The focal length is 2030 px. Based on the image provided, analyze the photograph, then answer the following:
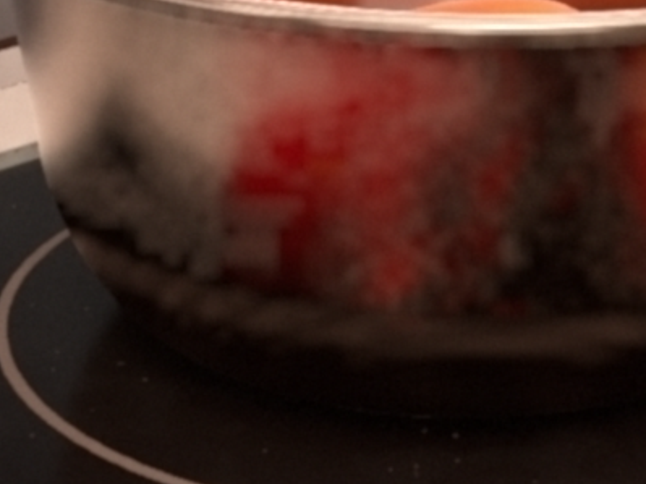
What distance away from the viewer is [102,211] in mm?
224

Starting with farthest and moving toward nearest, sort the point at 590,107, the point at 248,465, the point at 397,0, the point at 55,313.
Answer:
1. the point at 397,0
2. the point at 55,313
3. the point at 248,465
4. the point at 590,107

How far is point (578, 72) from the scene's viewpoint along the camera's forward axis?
0.638 ft

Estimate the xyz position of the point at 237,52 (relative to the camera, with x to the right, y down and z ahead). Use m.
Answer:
(-0.008, -0.019, 0.199)

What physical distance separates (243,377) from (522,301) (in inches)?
1.45

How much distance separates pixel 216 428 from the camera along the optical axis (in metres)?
0.23

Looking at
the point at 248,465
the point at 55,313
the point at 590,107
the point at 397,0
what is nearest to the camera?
the point at 590,107

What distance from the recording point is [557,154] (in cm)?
19.9

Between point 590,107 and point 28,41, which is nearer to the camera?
point 590,107

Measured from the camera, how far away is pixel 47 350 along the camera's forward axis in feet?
0.80

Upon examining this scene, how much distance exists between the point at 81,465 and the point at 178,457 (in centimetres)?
1.0

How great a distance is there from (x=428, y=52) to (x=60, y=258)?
0.09 m

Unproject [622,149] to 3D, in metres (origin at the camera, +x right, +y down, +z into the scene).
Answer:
(0.030, -0.009, 0.200)

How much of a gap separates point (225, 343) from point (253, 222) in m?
0.02

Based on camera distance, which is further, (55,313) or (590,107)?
(55,313)

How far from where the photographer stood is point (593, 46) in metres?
0.19

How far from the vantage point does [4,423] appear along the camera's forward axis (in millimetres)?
228

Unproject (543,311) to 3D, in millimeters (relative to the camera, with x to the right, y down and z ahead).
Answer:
(23, 7, 208)

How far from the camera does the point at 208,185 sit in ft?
0.69

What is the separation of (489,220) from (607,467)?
0.111 feet

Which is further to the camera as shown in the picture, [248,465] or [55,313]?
[55,313]

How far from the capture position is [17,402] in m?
0.23
